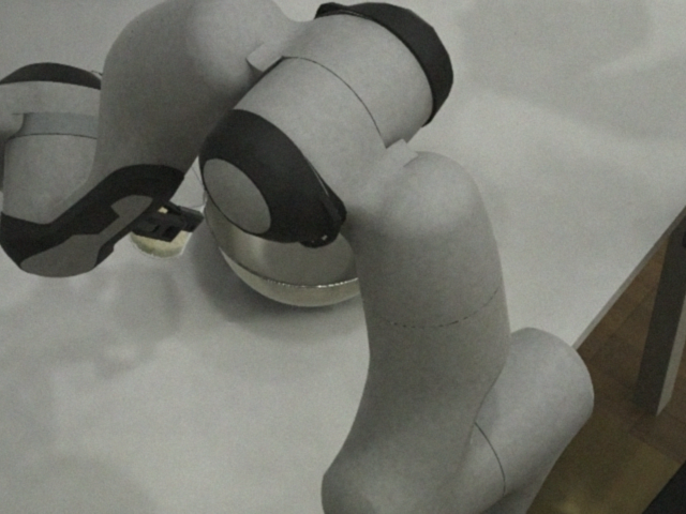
foreground pick, pixel (72, 453) vs pixel (399, 112): Pixel (399, 112).
more distant: pixel (336, 33) or pixel (241, 316): Pixel (241, 316).
distance between pixel (251, 8) and pixel (399, 112): 14 cm.
d(pixel (336, 33), pixel (72, 453)): 75 cm.
pixel (241, 316) to pixel (51, 48) straight line: 33 cm.
depth at pixel (51, 48): 259 cm.
